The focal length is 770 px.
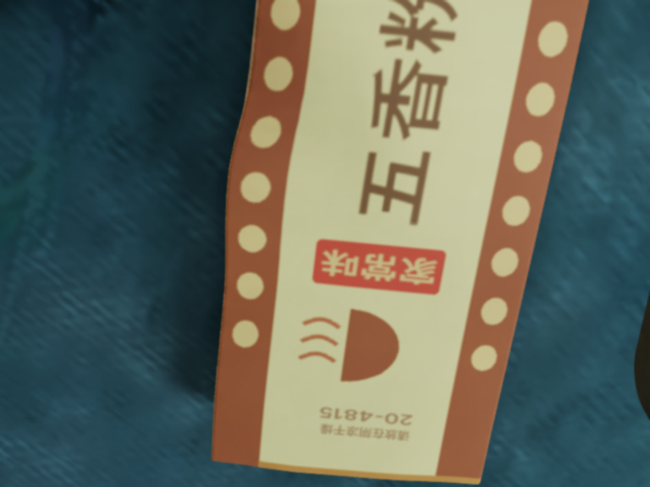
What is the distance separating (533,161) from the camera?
146 mm

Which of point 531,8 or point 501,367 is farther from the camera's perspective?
point 501,367

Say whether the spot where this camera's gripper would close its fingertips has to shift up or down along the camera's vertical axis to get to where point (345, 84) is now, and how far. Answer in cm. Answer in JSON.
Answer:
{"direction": "up", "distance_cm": 3.5}

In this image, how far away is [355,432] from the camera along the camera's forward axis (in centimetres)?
16.8

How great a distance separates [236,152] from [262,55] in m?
0.018

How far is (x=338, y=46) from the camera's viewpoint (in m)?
0.137

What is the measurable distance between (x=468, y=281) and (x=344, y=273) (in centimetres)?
2.5

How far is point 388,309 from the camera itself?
6.17 inches

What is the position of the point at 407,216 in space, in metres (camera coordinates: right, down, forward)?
(0.016, -0.005, 0.149)

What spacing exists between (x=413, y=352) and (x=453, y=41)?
64 mm

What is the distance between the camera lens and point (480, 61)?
0.139 m

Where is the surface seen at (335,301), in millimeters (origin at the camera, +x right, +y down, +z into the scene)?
(2, 12, 156)

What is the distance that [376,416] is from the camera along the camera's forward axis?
166 millimetres

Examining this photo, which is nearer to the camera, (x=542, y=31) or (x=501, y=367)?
(x=542, y=31)

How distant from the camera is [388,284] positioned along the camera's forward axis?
0.155 meters

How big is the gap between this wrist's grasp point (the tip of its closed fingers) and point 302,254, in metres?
0.058

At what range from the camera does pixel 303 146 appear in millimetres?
143

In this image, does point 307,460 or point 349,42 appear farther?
point 307,460

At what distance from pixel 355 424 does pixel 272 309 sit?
3.2 cm

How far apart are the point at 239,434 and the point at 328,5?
92 mm

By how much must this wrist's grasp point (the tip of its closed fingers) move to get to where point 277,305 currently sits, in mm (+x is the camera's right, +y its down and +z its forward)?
(-7, 7, 63)

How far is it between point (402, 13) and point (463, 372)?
7.5 centimetres

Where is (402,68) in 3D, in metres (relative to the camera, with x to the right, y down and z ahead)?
(0.014, -0.032, 0.139)

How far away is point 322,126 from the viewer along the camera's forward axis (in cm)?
14.2
